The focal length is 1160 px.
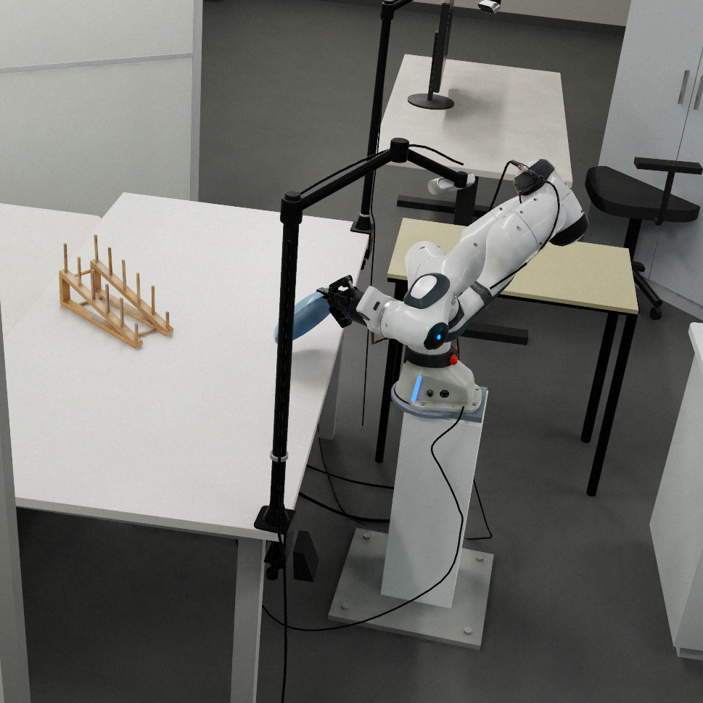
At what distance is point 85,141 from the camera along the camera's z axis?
13.138 feet

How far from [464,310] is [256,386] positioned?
1.706 ft

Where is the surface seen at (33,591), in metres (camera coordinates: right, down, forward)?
(-0.867, 0.655, 3.163)

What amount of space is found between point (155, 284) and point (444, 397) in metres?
0.852

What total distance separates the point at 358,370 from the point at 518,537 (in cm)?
106.9

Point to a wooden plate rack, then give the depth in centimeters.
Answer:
(118,329), 286.2 centimeters

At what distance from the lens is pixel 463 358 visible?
4.521 meters

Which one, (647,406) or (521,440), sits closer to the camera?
(521,440)

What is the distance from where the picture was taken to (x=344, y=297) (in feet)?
8.823

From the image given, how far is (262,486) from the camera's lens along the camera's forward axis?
239.4 centimetres

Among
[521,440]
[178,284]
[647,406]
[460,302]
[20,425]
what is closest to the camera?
[20,425]

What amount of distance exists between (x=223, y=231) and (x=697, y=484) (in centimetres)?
155.1

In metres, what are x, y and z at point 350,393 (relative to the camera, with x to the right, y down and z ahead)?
(-0.003, 0.153, 4.215)

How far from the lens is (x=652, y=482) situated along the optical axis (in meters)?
3.884

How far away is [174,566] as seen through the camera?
3.304m

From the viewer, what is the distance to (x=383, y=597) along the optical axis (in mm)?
3238

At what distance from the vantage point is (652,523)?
11.579 feet

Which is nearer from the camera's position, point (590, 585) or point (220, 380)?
point (220, 380)
